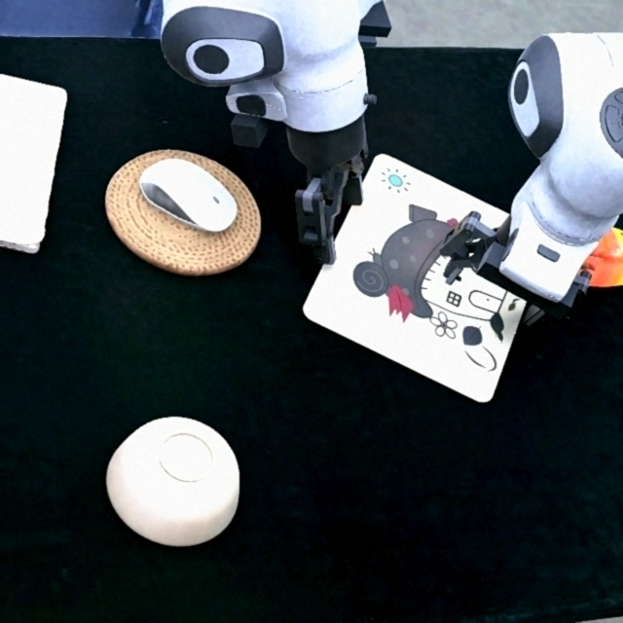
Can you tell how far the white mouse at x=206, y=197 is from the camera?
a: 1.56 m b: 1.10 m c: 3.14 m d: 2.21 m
a
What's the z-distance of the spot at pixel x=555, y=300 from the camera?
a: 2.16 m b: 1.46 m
b
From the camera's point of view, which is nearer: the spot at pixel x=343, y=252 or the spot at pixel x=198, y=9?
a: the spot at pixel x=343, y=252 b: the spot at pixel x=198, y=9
b
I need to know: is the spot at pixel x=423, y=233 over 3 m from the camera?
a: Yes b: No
b
